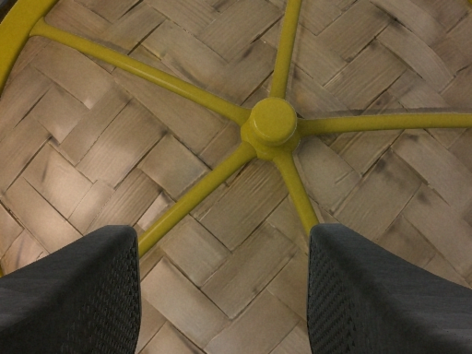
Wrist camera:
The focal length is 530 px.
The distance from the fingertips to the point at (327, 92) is 8.3 centimeters.
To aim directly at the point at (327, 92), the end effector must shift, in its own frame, up.
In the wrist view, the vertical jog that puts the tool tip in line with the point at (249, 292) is 3.1 centimeters down.
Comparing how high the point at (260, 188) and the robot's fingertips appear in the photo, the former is higher.
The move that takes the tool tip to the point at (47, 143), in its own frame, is 6.1 centimeters to the left, 0.7 centimeters up and 7.6 centimeters forward.
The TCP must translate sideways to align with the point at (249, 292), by 0.6 centimeters to the right.
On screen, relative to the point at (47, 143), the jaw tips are lower.
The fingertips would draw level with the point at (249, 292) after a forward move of 4.5 centimeters.
